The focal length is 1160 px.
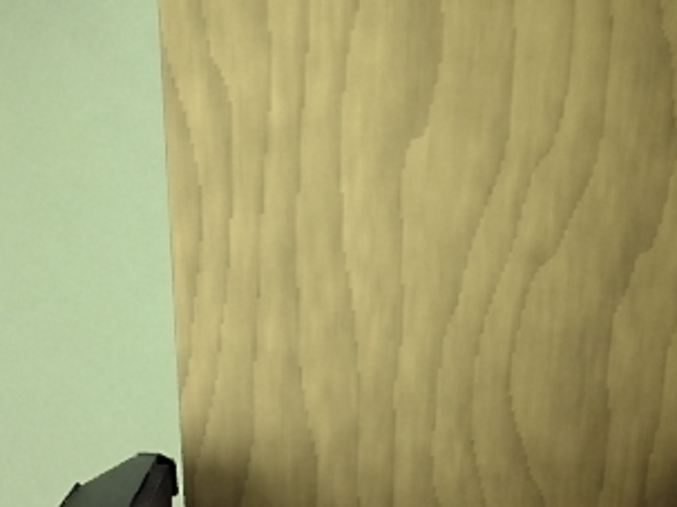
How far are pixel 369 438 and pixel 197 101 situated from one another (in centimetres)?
3.7

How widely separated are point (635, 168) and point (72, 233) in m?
0.29

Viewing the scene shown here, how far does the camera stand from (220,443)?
0.11m

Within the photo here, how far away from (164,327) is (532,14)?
28.0 cm

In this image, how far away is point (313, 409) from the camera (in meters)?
0.11

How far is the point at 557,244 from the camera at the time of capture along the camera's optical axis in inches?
4.43

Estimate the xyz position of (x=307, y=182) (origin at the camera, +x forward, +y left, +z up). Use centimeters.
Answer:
(10.7, 0.3, 0.7)

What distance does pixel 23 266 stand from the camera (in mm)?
403

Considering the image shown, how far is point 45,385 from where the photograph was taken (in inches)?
16.55

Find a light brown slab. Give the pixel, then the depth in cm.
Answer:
[369, 387], 11.3 cm

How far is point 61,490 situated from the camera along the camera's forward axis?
43.9 cm

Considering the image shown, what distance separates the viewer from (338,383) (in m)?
0.11

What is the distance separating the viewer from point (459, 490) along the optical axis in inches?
4.65

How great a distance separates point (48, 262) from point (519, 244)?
1.004ft

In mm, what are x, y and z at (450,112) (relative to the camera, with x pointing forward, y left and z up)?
(107, -10, 13)
